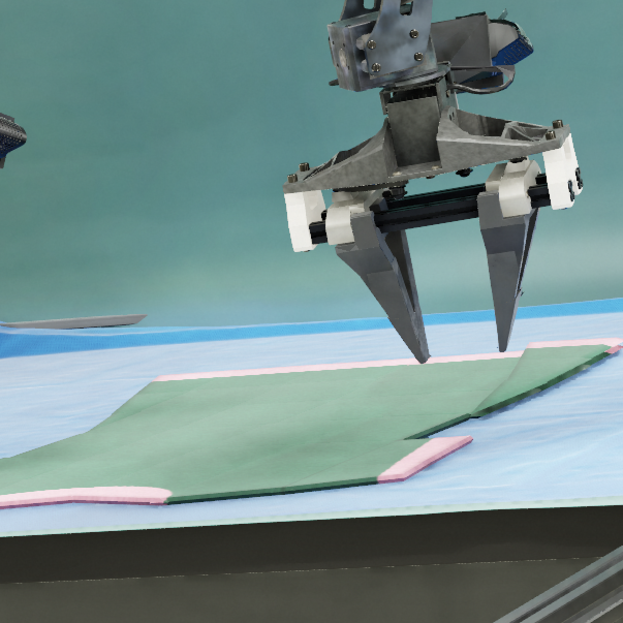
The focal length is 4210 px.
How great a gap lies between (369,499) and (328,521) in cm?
3.2

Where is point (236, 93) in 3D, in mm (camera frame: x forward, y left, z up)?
(2923, 52, 151)

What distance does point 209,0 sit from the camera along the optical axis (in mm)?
2919

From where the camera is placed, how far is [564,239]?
111.05 inches

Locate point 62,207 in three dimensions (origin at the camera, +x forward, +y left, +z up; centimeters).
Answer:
(299.9, 17.7, 7.4)

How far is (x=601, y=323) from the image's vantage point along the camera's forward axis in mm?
2732

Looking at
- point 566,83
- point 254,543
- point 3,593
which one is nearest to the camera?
point 254,543

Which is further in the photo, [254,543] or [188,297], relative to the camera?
[188,297]

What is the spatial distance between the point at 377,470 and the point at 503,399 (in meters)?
0.206

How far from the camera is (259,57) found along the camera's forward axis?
291.0 cm

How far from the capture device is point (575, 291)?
2.807 m

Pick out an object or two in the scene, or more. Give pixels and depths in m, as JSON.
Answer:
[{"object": "short-sleeved garment", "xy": [320, 439], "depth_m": 2.349}]

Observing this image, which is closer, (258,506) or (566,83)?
(258,506)

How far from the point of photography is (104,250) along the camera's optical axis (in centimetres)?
298.4

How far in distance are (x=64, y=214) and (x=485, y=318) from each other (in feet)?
1.142

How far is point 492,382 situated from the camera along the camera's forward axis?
8.164 ft

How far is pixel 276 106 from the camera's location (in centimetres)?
291.0

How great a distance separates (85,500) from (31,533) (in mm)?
73
